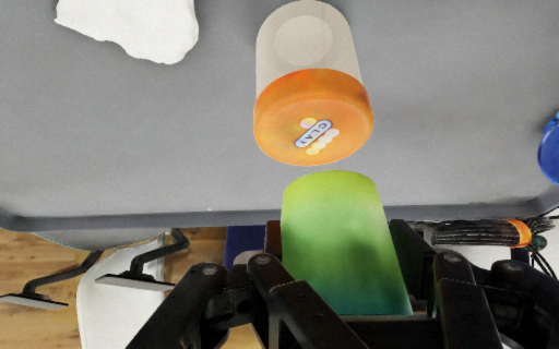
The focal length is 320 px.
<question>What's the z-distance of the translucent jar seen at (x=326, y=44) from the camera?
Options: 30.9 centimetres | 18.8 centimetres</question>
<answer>18.8 centimetres</answer>
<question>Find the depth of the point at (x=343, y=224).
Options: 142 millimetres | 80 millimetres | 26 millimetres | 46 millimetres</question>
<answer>142 millimetres</answer>
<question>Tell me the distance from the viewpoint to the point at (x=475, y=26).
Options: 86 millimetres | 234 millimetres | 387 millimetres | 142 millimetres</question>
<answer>234 millimetres</answer>
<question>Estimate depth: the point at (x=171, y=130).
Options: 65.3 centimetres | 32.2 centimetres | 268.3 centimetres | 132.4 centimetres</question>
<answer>32.2 centimetres</answer>
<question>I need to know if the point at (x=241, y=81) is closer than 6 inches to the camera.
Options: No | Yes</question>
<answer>No</answer>
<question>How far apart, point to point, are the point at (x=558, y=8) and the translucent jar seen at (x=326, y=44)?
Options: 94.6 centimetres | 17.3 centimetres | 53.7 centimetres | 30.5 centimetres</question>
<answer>17.3 centimetres</answer>
